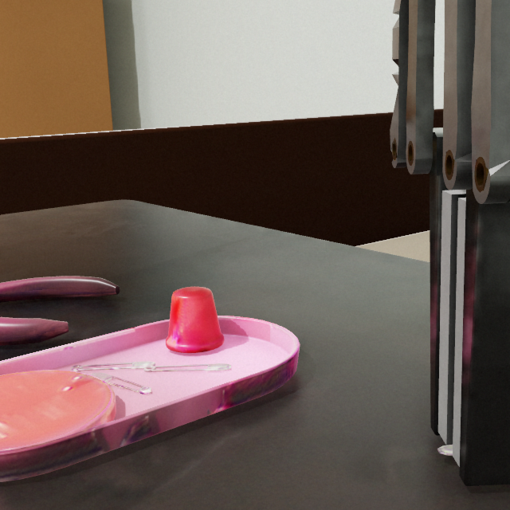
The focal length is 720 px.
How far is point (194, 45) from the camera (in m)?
2.044
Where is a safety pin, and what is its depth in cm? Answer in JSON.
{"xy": [107, 377], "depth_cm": 22.6}
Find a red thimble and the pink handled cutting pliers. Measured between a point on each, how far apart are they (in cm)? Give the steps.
Red thimble: pixel (190, 319), depth ≈ 24.3 cm
Pink handled cutting pliers: pixel (103, 288), depth ≈ 32.0 cm
Offset in the image plane ≈ 4.6 cm
Depth offset = 32.0 − 24.3 = 7.7 cm
Distance = √(offset in the image plane² + depth offset²) = √(4.6² + 7.7²) = 9.0 cm
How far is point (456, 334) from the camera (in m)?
0.162
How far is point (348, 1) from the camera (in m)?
1.546
